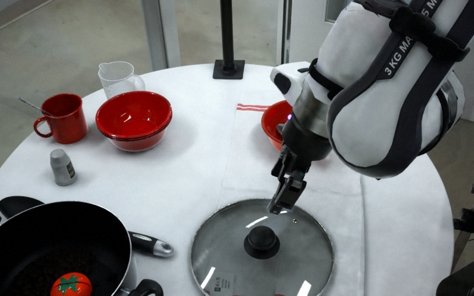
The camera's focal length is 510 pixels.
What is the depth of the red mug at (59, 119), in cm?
105.9
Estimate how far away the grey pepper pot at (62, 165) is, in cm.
106.0
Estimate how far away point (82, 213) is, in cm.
86.0
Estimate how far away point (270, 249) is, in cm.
83.8
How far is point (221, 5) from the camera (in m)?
1.183
